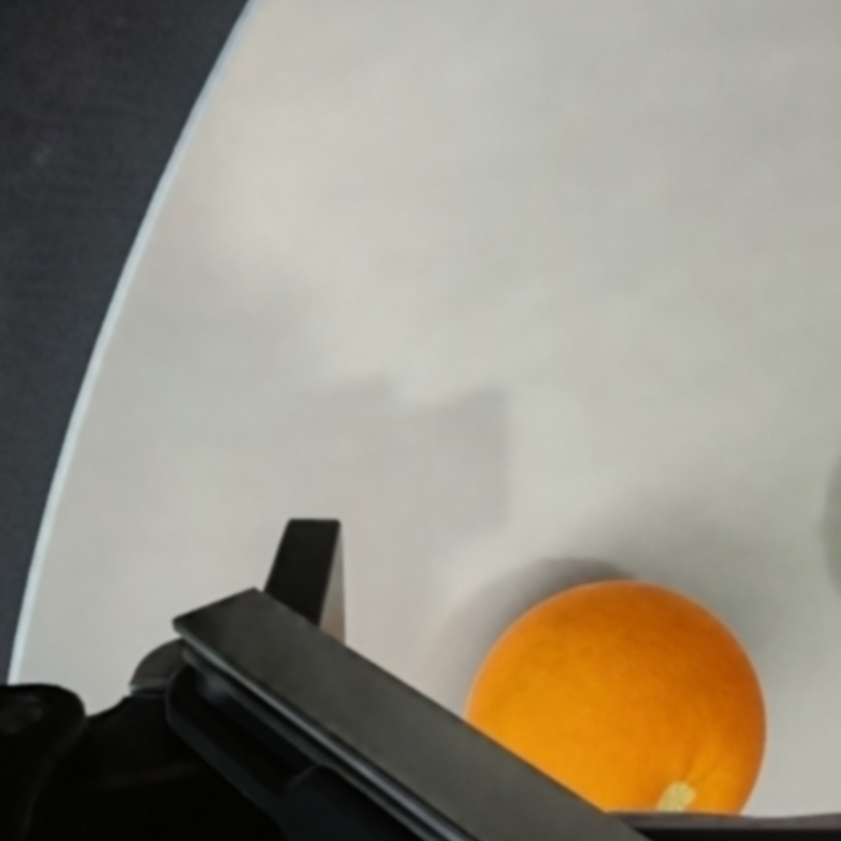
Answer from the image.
<question>Does the direction the gripper faces take it within 3.7 cm of the spot at pixel (x=783, y=209)? Answer yes or no.</question>
<answer>no</answer>
<question>Where does the spot at pixel (x=741, y=163) sit, left or right, with respect to the gripper?</question>
<answer>right</answer>
<question>Euclidean distance, fingertips → the spot at pixel (x=622, y=154) (centimetres)?</question>
<answer>12.4</answer>
<question>What is the depth gap between the gripper fingertips and the spot at pixel (x=741, y=163), along the approach direction only (centimetres)?</question>
<answer>12.8</answer>
<question>In the direction the gripper is pointing, how far off is the spot at pixel (x=783, y=209) (centimetres)?</question>
<answer>13.2</answer>
<question>What up/down adjustment of the end effector, in its own frame, centers it on the spot at pixel (x=741, y=163) (centimetres)? Use signs: + is up.</question>
<answer>+3.6</answer>
